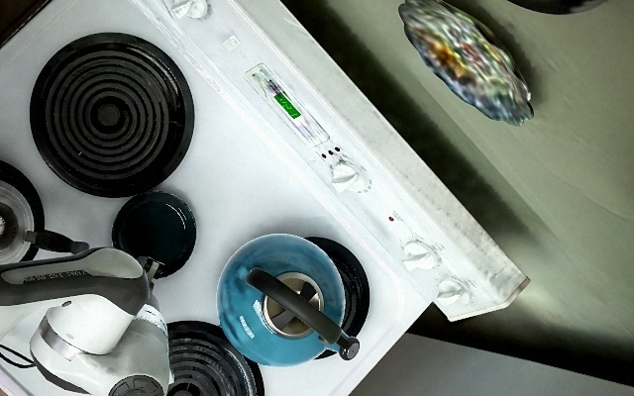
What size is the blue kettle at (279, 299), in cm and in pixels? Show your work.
Physical size ≈ 19.9 cm
Edge pixels: (262, 236), (298, 365)
Apparent size = √((298 - 262)² + (365 - 236)²) = 134 px
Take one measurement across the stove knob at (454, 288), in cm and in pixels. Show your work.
Physical size ≈ 3.8 cm
Edge pixels: (454, 278), (454, 303)
Apparent size = 303 - 278 = 25 px
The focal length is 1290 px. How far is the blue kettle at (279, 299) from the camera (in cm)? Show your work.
Distance from the camera = focal length × physical size / apparent size = 1290 × 19.9 / 134 = 191.6 cm
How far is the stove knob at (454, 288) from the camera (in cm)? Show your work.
Distance from the camera = focal length × physical size / apparent size = 1290 × 3.8 / 25 = 196.1 cm
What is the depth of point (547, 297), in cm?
215.8
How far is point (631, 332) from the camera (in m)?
1.996
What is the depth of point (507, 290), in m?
1.868
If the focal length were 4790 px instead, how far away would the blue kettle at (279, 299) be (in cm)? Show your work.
Distance from the camera = focal length × physical size / apparent size = 4790 × 19.9 / 134 = 711.4 cm
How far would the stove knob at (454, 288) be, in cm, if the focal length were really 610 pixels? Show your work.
Distance from the camera = focal length × physical size / apparent size = 610 × 3.8 / 25 = 92.7 cm
